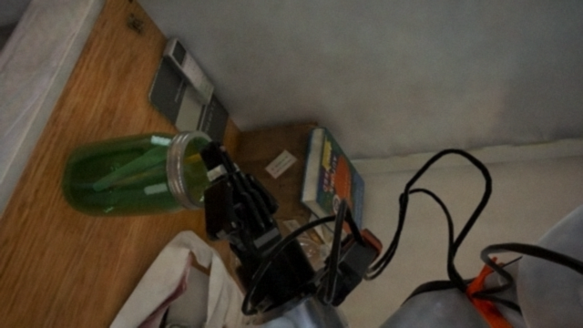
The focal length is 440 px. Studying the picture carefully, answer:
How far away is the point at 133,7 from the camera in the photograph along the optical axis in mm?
660

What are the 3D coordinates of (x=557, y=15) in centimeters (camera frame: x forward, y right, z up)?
(61.3, 37.5, 21.0)

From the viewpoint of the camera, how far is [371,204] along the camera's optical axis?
0.997 m

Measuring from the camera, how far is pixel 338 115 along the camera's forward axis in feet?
2.846

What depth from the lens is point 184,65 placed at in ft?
2.420

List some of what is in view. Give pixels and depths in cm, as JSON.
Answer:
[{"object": "small white remote control", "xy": [192, 70], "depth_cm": 76.0}, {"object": "grey booklet", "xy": [188, 110], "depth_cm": 76.1}]

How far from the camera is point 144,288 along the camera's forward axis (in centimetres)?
60.0

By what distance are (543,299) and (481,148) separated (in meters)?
0.772

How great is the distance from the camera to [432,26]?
654mm

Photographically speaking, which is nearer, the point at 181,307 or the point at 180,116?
the point at 181,307

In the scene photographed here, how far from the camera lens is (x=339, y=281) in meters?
0.344

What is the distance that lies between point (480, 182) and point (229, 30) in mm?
611

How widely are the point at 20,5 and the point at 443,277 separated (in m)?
0.881

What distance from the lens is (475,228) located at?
88.6 centimetres

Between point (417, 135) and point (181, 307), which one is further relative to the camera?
point (417, 135)

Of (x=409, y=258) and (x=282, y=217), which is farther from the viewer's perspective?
(x=409, y=258)

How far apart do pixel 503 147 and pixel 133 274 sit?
74.1 centimetres

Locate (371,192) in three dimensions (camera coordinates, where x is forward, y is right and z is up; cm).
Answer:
(101.2, 18.5, -6.7)
